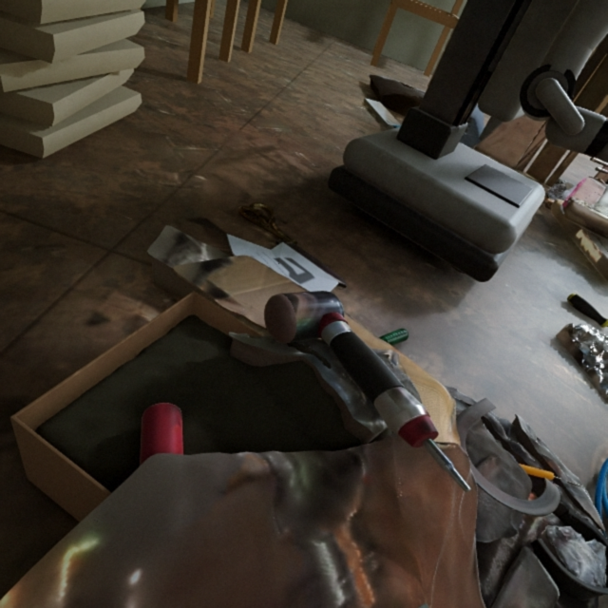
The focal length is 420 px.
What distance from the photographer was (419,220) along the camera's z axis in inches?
40.21

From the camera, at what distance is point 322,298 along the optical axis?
52.5cm

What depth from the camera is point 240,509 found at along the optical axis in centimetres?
37.1

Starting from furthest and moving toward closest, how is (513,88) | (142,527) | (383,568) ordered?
(513,88) → (383,568) → (142,527)

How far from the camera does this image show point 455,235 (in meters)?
1.002

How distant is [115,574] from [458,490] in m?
0.351

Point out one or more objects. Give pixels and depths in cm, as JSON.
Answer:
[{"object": "brass handled scissors", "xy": [284, 239], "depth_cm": 96.5}]

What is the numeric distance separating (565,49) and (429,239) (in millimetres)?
434

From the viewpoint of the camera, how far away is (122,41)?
1.071 metres

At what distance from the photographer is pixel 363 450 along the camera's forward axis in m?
0.451

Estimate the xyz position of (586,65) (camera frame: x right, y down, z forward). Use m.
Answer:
(1.182, -0.999, 1.754)

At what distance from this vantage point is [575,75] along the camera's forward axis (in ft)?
2.425

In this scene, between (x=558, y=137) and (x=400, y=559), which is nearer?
(x=400, y=559)

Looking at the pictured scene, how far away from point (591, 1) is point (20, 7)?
0.972 m

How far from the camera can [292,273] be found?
0.846 m

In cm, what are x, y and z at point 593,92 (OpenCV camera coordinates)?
(122.6, -89.6, 177.7)

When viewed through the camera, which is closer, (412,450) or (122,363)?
(412,450)

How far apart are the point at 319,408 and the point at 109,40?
100.6 cm
